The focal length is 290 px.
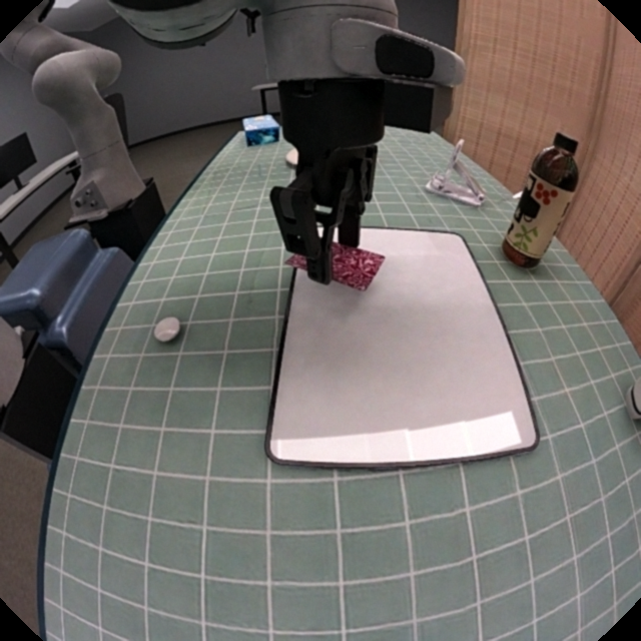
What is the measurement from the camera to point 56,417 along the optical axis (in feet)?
0.941

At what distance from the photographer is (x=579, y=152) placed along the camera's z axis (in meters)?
0.512

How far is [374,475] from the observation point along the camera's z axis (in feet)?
0.603

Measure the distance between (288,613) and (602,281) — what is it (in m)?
0.749

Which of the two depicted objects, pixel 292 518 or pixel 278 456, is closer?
pixel 292 518

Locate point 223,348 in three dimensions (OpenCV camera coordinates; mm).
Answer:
(-89, 25, 259)

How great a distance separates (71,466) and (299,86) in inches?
13.88

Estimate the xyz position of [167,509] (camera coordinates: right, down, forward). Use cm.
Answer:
(-11.3, 14.0, 16.4)

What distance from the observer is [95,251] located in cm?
45.7

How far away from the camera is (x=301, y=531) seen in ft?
0.521

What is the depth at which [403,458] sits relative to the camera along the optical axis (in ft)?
0.611

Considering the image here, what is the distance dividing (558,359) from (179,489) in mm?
367

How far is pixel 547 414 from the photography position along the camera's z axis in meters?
0.196

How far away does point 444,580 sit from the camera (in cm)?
12.7

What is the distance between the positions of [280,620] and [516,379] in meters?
0.267

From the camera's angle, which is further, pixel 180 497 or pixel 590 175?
pixel 590 175

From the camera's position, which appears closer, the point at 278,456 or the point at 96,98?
the point at 278,456
